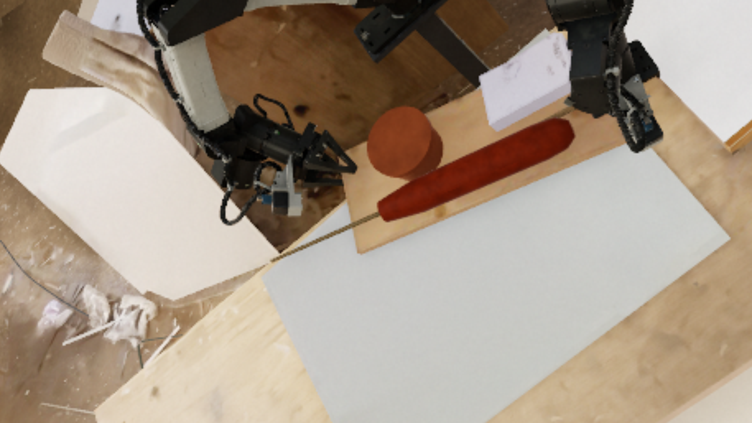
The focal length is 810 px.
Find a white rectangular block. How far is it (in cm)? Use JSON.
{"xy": [512, 83], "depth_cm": 117.6}
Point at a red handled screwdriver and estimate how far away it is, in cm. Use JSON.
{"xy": [466, 168], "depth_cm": 115.0}
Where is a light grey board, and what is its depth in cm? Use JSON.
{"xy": [389, 385], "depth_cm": 119.4}
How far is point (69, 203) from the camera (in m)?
2.057
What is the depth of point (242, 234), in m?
2.015
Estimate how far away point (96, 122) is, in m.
1.778
